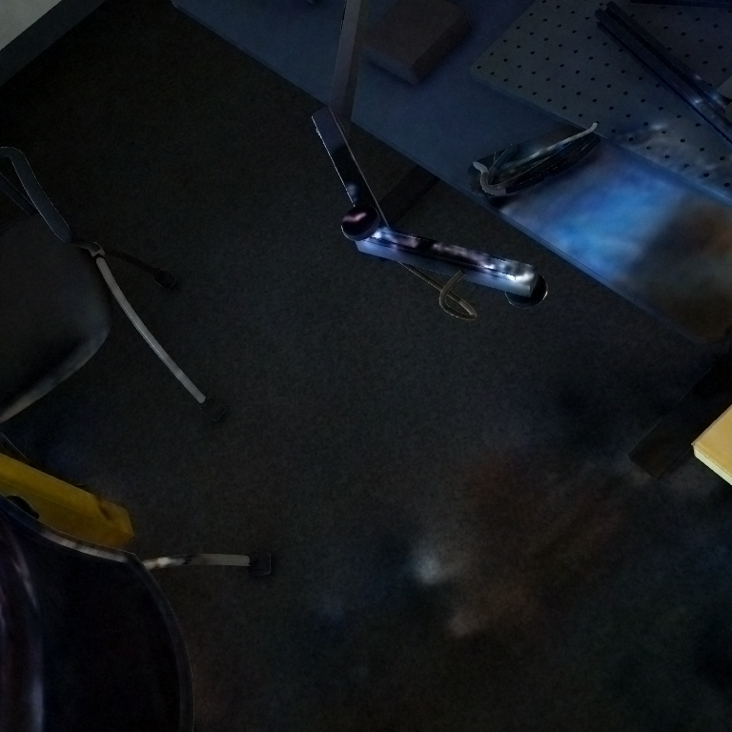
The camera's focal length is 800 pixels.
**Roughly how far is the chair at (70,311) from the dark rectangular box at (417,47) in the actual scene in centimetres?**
About 93 centimetres

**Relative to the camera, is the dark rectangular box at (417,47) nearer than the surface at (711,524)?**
Yes

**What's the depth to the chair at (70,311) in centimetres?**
About 164 centimetres

